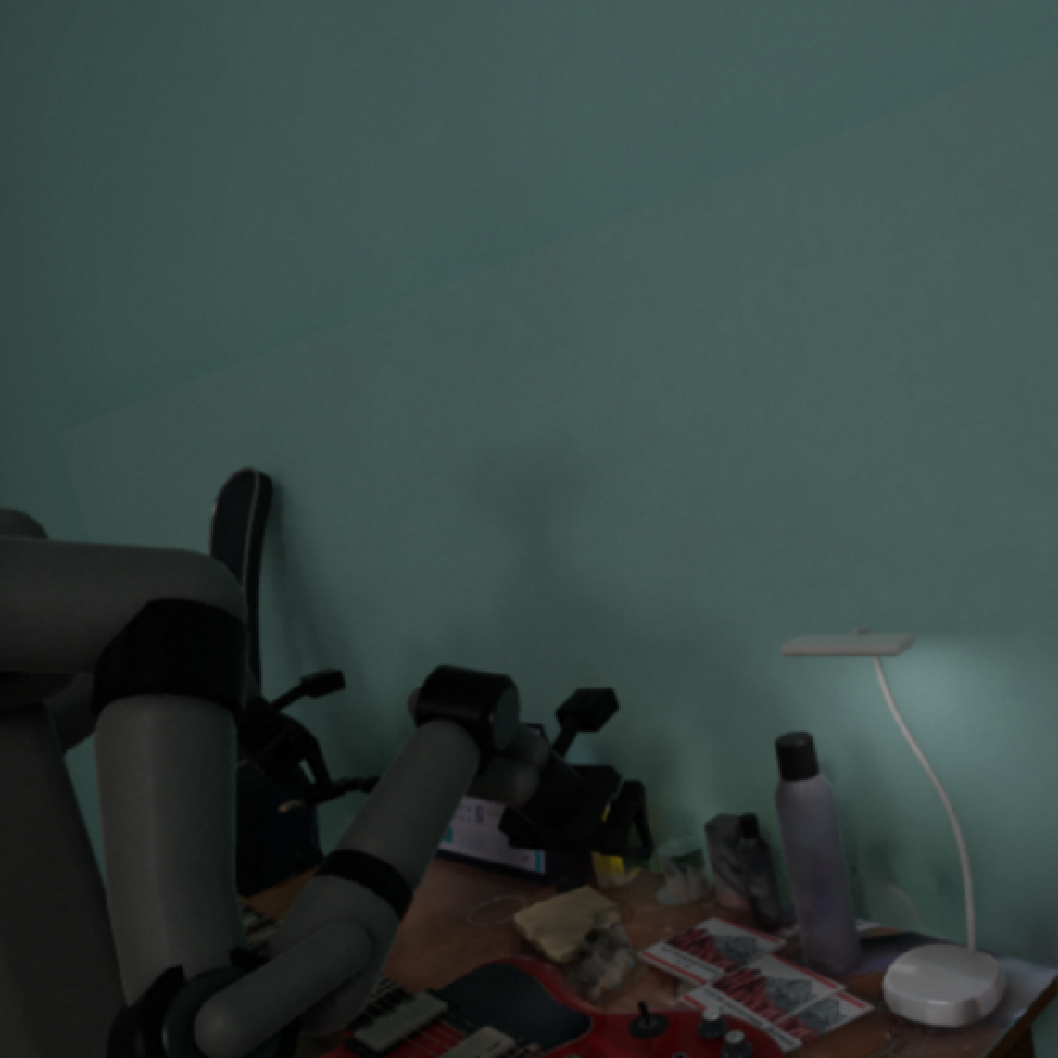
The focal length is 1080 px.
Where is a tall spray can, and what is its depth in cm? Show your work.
Pixel: (803, 819)
Opposite edges: (792, 731), (835, 974)
Apparent size = √((835 − 792)² + (974 − 731)²) = 247 px
Real size ≈ 22.1 cm
Distance = focal length × real size / apparent size = 1080 × 22.1 / 247 = 96.6 cm
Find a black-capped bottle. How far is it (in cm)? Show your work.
Pixel: (766, 912)
Opposite edges: (746, 813), (769, 924)
Apparent size = √((769 − 746)² + (924 − 813)²) = 113 px
Real size ≈ 11.3 cm
Distance = focal length × real size / apparent size = 1080 × 11.3 / 113 = 108.0 cm
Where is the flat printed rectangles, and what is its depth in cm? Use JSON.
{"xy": [721, 944], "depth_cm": 104.5}
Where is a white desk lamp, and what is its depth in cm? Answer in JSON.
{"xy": [962, 986], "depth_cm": 86.5}
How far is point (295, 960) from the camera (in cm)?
61.1
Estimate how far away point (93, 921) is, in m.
0.761
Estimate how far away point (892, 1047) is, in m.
0.842
